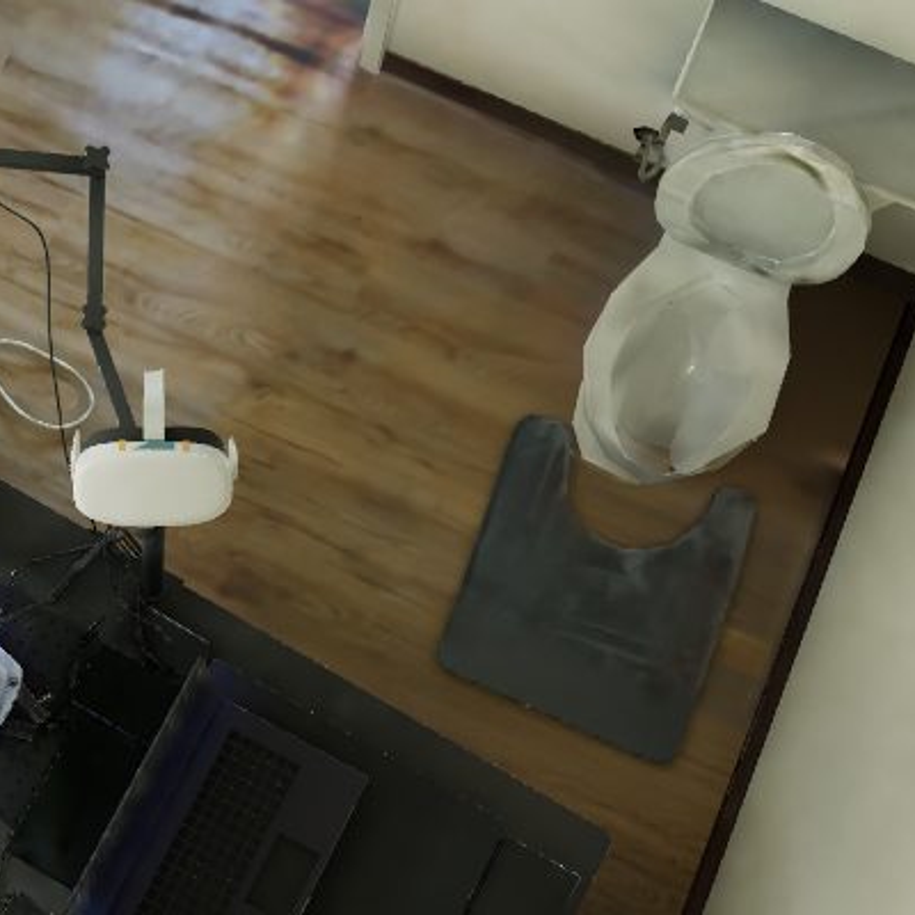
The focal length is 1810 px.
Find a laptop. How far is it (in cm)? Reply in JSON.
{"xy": [216, 769], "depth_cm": 256.9}
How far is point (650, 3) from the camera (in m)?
3.232
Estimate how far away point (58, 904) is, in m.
2.646
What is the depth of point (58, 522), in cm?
279.1
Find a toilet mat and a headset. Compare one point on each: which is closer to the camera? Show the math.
Toilet mat: at (653, 634), depth ≈ 359.2 cm
Headset: at (124, 486), depth ≈ 203.8 cm
Comparison: 203.8 < 359.2
Closer: headset
